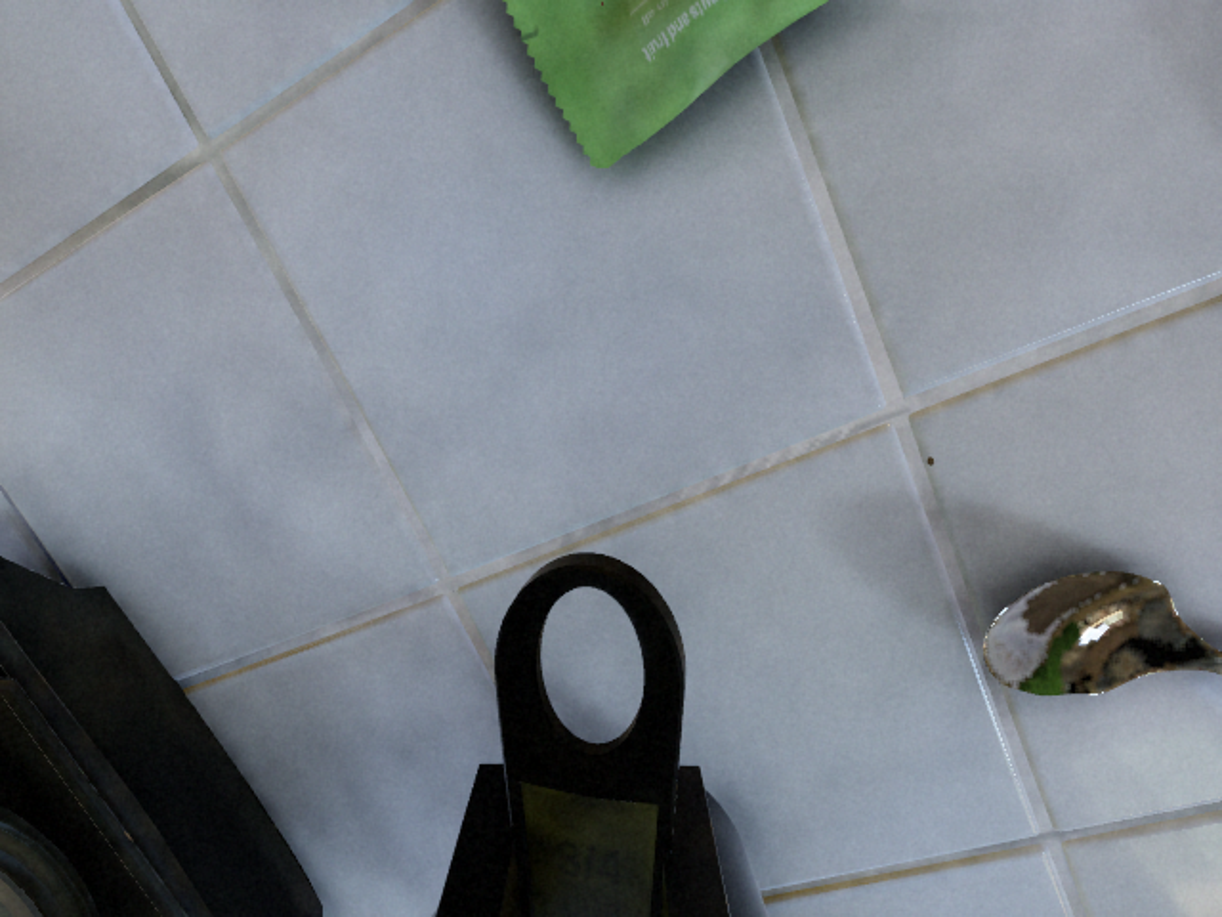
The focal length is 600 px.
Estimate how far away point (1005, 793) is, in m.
0.140
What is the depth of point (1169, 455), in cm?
11.5
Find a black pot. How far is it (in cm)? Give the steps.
Position in the image: (621, 786)
Edges: (500, 734), (681, 734)
Apparent size = 681 − 500 = 181 px
Physical size ≈ 2.3 cm
Distance from the camera = focal length × physical size ÷ apparent size = 600 × 2.3 ÷ 181 = 7.6 cm
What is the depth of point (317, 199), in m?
0.128
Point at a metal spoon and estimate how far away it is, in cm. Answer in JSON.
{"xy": [1114, 612], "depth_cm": 12.3}
